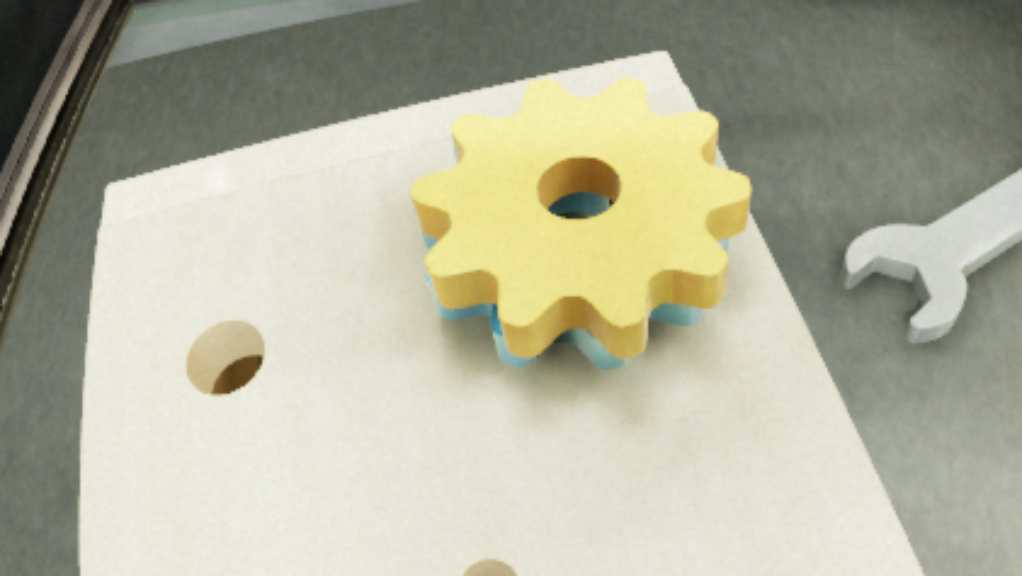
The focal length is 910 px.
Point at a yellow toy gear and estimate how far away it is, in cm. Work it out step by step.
Position in the image: (663, 205)
Endpoints: (418, 218), (747, 218)
Size in the image = 747 - 418 = 329 px
True size ~ 5.3 cm
Distance = focal length * true size / size in the image = 910 * 5.3 / 329 = 14.7 cm
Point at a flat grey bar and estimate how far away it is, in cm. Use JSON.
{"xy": [943, 263], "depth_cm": 30.2}
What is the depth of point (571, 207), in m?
0.163
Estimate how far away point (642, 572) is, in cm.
12.2
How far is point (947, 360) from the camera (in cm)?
28.9
